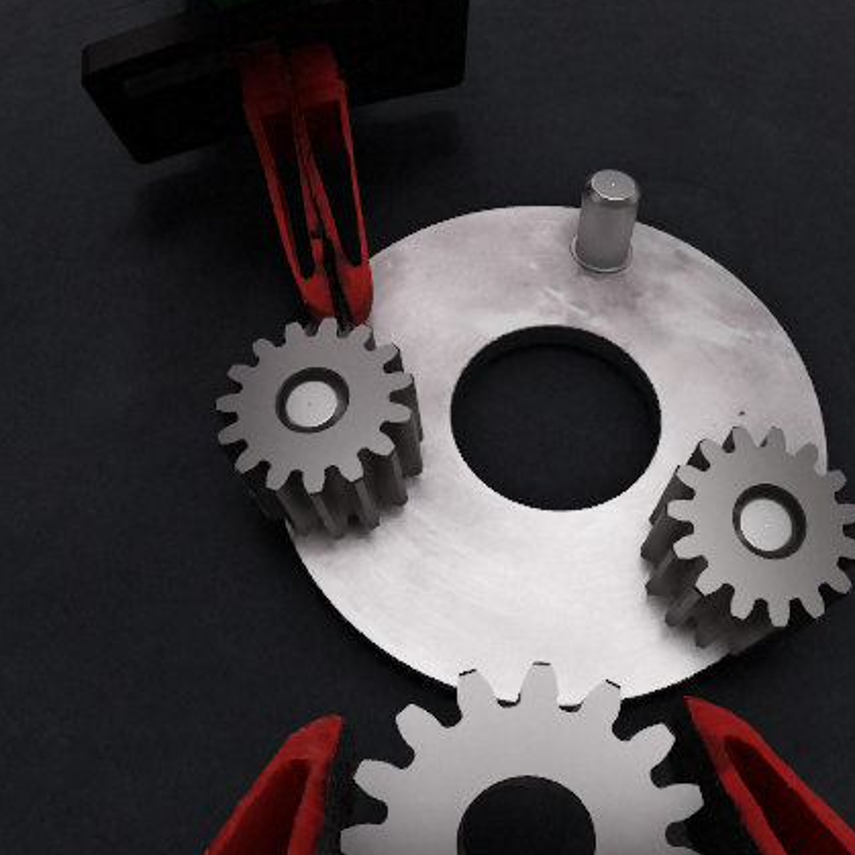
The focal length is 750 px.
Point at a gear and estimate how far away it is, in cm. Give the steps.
Pixel: (260, 449)
Opposite edges: (242, 481), (410, 373)
Size in pixels = √((410 - 242)² + (481 - 373)²) = 200 px
Real size ≈ 4.0 cm
Distance from the camera = focal length × real size / size in pixels = 750 × 4.0 / 200 = 15.0 cm
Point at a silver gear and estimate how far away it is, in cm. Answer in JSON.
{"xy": [692, 562], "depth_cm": 13.6}
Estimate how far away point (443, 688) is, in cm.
15.9
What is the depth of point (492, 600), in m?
0.16
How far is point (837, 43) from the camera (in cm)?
25.8
